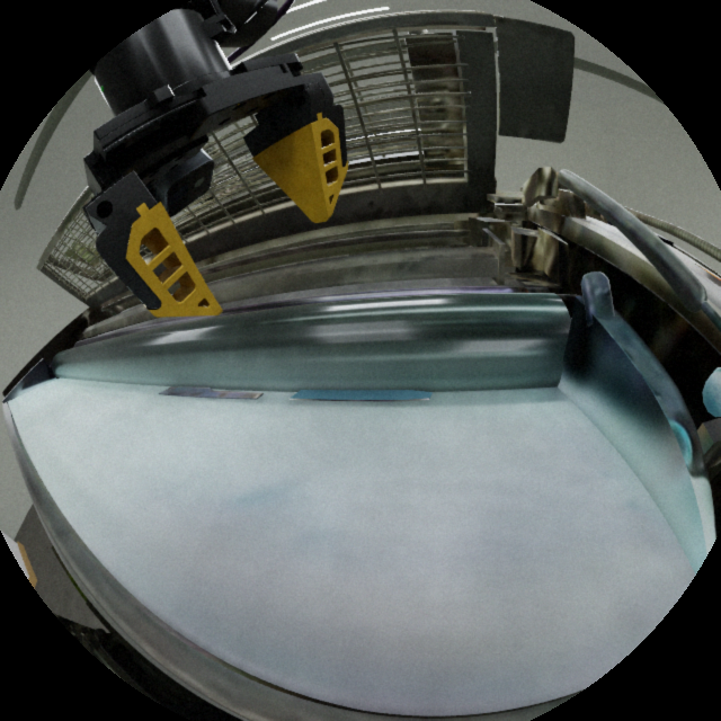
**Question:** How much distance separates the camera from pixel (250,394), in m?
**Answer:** about 0.219 meters

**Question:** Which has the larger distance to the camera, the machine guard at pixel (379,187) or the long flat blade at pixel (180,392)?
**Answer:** the machine guard

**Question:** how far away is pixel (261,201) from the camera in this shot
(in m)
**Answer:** about 0.403 meters

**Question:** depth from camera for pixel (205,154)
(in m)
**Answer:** about 0.124 meters

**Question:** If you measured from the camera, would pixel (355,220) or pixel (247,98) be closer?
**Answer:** pixel (247,98)

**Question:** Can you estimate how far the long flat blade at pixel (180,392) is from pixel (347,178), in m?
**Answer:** about 0.379 meters

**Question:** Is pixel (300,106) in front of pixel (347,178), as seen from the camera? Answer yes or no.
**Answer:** yes

